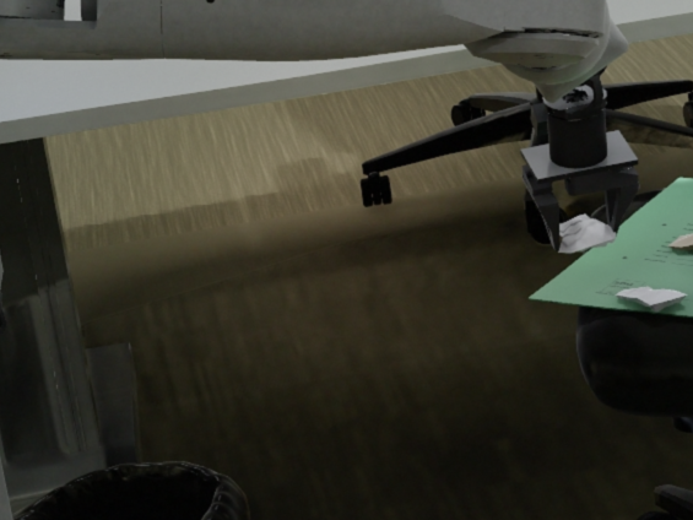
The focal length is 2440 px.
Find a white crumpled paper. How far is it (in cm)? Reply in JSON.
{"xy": [583, 227], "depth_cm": 246.0}
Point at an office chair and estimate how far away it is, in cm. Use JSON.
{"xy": [499, 123], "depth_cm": 439.9}
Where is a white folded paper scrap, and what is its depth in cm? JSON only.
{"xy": [655, 301], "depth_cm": 242.6}
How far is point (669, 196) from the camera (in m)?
2.73
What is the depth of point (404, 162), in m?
4.42
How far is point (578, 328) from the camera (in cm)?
249.9
